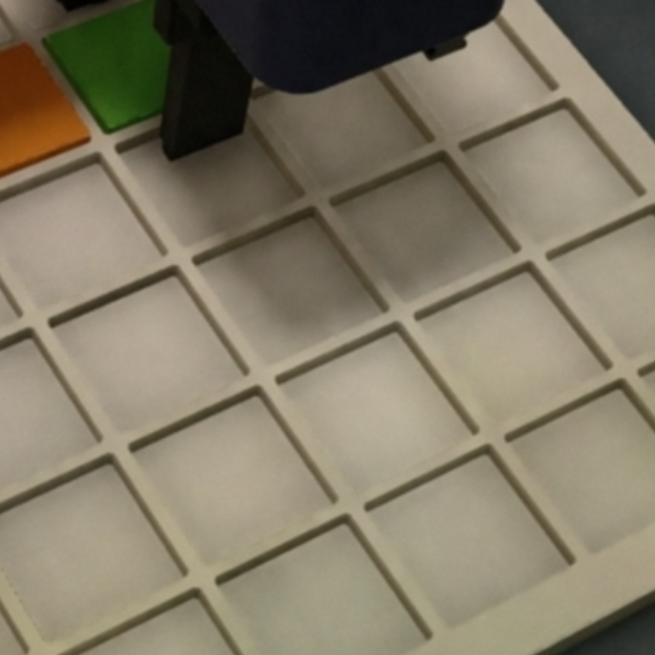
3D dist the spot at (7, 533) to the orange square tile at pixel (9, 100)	0.09m
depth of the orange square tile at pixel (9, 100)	0.47m
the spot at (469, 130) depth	0.48m
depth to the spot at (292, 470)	0.43m
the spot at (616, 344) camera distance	0.46m
